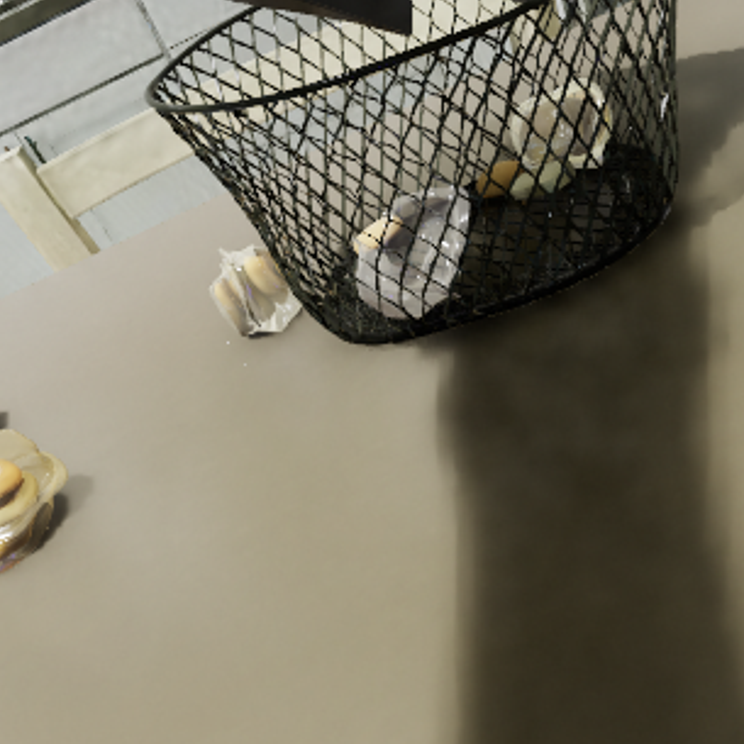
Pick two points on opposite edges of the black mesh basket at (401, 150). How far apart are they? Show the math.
True span ≈ 17.4 cm
Opposite edges: (246, 219), (675, 29)
Span in the image = sqrt((675 - 246)^2 + (219 - 29)^2) = 469 px
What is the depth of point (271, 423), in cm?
33.2
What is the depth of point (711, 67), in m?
0.418
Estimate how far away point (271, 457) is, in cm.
31.5
